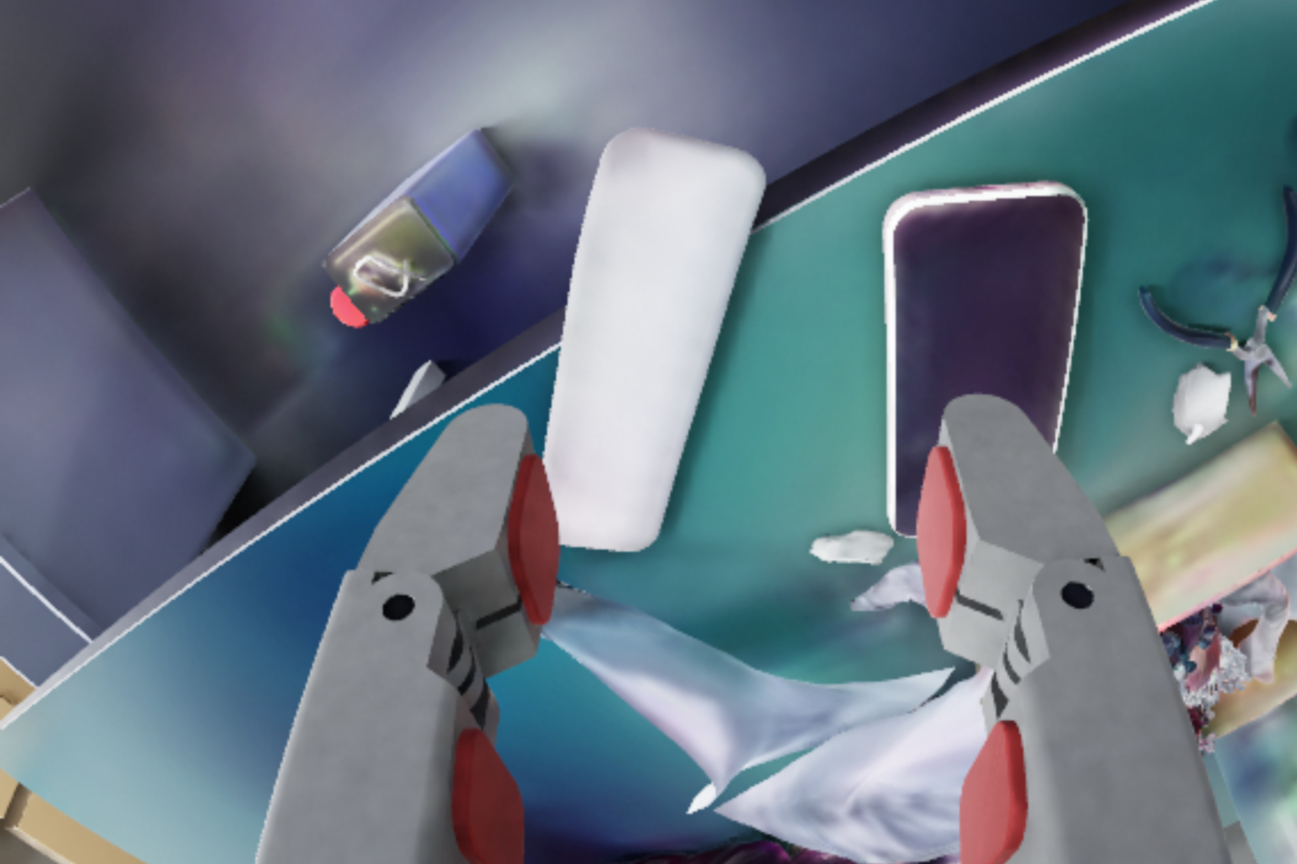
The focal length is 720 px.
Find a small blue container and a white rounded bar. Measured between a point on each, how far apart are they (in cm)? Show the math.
Small blue container: at (365, 292), depth ≈ 79.4 cm
White rounded bar: at (700, 204), depth ≈ 23.2 cm
Difference across the image ≈ 43.5 cm
Depth difference = 79.4 - 23.2 = 56.2 cm
Straight-line distance = sqrt(difference across the image^2 + depth difference^2) = sqrt(43.5^2 + 56.2^2) = 71.1 cm
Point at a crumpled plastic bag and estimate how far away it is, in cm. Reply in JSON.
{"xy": [887, 771], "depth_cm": 33.3}
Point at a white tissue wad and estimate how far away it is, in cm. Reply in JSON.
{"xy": [1204, 388], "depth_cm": 28.7}
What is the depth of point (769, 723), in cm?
31.3
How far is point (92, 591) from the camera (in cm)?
84.3
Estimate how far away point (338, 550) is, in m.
0.34
